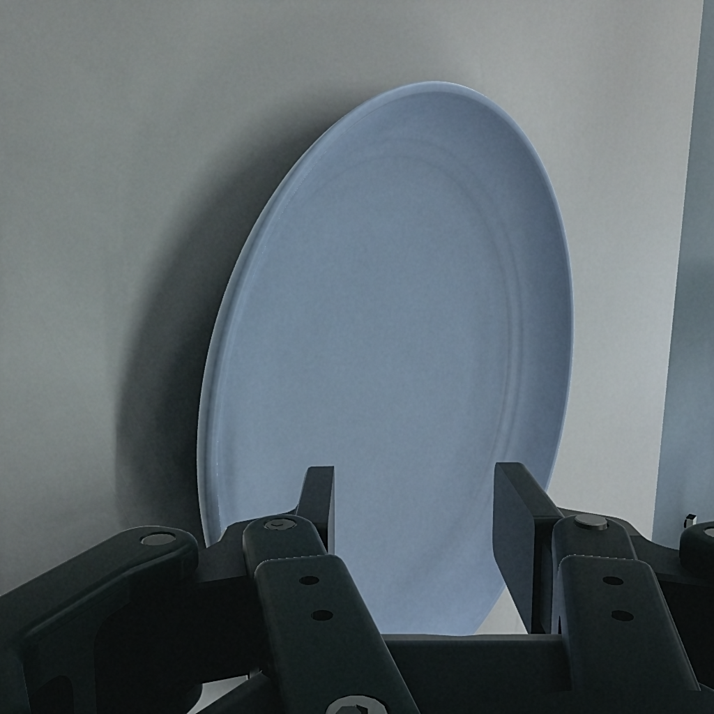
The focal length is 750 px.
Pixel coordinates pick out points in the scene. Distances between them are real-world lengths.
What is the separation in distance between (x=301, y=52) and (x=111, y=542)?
15.4cm

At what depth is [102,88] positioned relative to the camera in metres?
0.168

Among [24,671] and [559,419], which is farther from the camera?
[559,419]

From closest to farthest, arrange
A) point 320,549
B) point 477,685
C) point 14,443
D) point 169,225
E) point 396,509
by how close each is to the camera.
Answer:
point 477,685 → point 320,549 → point 14,443 → point 169,225 → point 396,509

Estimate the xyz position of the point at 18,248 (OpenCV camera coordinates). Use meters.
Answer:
(-0.072, -0.023, 0.158)

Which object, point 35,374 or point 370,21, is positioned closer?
point 35,374

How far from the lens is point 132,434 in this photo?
0.187 meters

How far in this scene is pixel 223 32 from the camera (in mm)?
192

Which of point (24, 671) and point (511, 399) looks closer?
point (24, 671)

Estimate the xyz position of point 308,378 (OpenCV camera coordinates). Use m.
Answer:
(-0.015, 0.006, 0.226)

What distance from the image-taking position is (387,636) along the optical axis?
0.093m

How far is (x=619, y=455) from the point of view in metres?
0.468

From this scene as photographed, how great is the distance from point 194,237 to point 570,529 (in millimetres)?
121

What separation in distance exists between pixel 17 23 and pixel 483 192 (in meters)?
0.170

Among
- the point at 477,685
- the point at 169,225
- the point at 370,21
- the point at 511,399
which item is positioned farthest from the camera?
the point at 511,399

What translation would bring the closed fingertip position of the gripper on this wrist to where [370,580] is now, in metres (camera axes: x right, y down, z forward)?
(-0.008, 0.045, 0.096)

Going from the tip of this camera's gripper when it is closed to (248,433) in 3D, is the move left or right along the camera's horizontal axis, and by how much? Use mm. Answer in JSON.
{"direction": "left", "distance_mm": 43}

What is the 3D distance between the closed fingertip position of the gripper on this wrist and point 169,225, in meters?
0.091

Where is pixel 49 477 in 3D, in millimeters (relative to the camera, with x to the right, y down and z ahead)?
(-70, 28, 171)

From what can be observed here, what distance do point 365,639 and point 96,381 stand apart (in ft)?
0.394

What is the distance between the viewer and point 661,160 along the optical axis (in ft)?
1.491

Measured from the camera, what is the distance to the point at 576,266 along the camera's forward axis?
1.245 feet

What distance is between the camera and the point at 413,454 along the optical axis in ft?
0.906

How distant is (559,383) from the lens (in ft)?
1.048

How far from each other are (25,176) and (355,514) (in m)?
0.149

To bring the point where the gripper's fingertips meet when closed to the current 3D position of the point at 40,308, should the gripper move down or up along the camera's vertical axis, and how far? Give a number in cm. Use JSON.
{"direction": "up", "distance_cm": 4.4}

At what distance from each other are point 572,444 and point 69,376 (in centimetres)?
30.2
